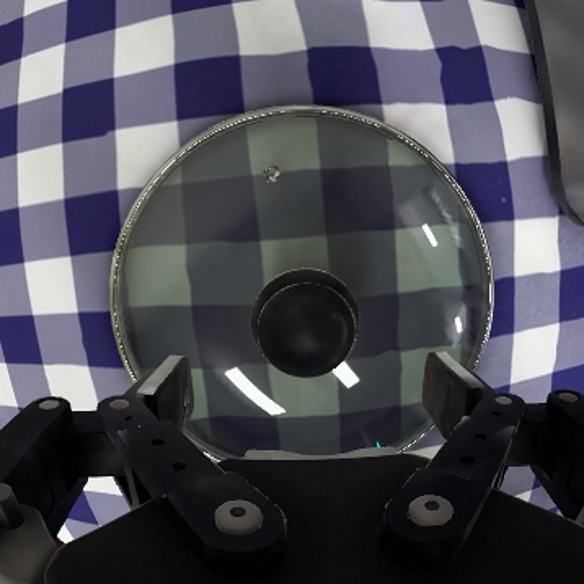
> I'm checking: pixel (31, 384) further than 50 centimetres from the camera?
no
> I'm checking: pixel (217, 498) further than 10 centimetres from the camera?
no
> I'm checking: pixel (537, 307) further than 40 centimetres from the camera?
no
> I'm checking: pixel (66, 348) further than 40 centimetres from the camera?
no
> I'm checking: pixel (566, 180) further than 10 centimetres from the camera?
yes
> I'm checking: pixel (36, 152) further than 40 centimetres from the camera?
no
